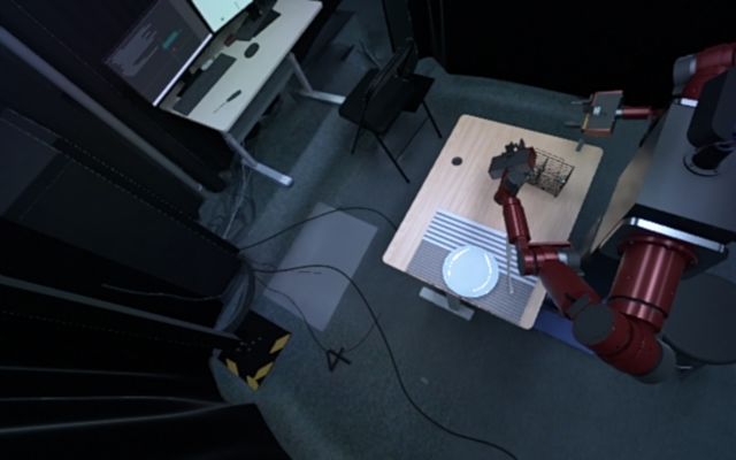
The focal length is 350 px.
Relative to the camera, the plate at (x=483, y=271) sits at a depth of 4 feet.
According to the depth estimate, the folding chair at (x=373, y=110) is 7 feet from the camera.
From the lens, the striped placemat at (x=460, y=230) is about 5 feet away.
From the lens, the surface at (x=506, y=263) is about 4 feet away.
